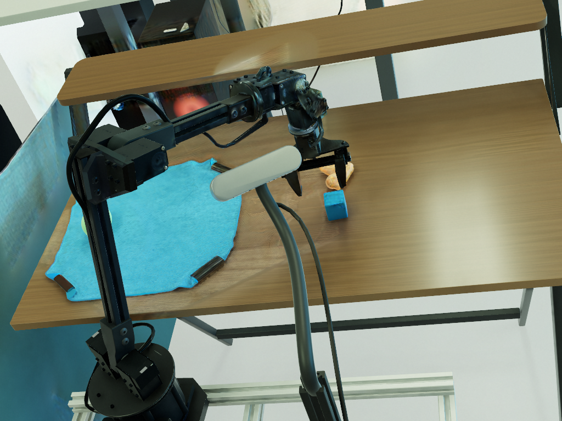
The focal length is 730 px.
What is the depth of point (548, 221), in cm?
94.6
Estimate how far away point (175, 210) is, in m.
1.14
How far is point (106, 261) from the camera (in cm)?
77.6
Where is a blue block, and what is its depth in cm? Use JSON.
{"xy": [335, 199], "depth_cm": 103.0}
